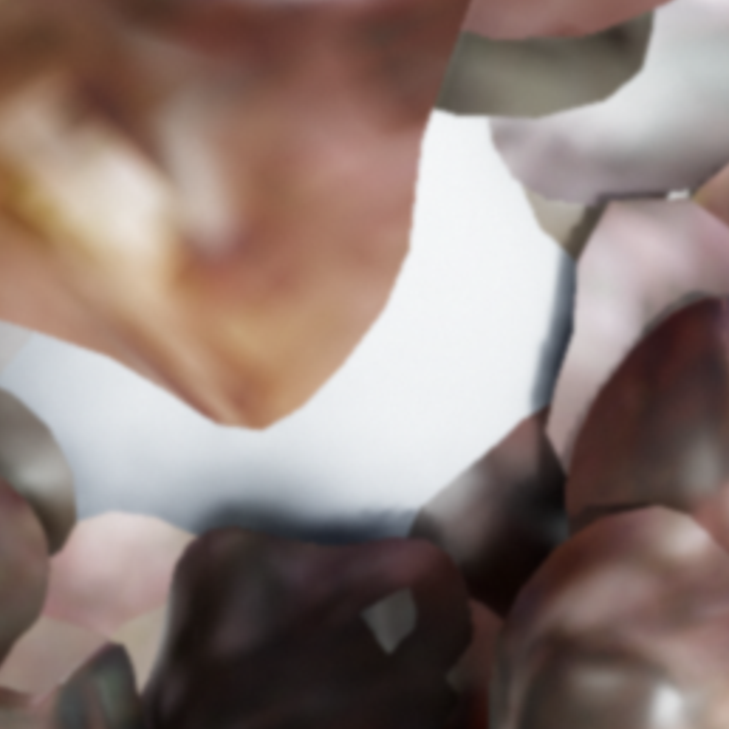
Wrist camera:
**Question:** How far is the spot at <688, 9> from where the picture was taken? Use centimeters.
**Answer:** 31.3 centimeters

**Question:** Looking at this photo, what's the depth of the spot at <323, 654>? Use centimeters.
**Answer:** 29.1 centimeters

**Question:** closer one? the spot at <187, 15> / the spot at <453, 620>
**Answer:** the spot at <187, 15>

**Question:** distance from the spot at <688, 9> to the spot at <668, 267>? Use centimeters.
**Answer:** 4.4 centimeters

